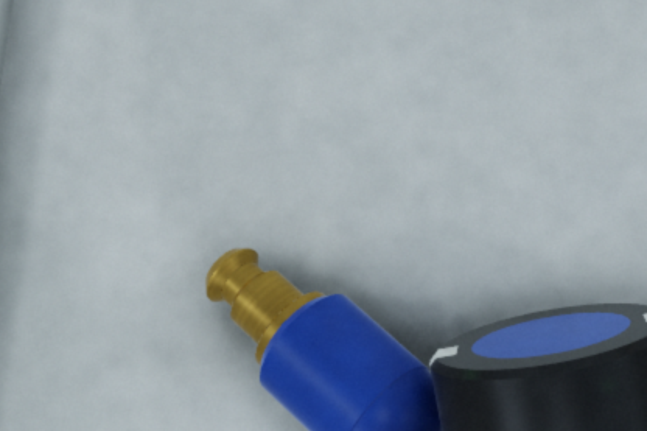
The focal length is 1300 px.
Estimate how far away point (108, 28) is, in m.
0.212
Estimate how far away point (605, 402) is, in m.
0.162
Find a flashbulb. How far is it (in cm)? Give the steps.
Position in the image: (328, 386)
Edge pixels: (280, 403), (364, 312)
Span in the image = sqrt((364 - 280)^2 + (403 - 312)^2) = 124 px
Physical span: about 1.8 cm
Distance from the camera = focal length * physical span / span in the image = 1300 * 1.8 / 124 = 18.9 cm
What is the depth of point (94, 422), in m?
0.202
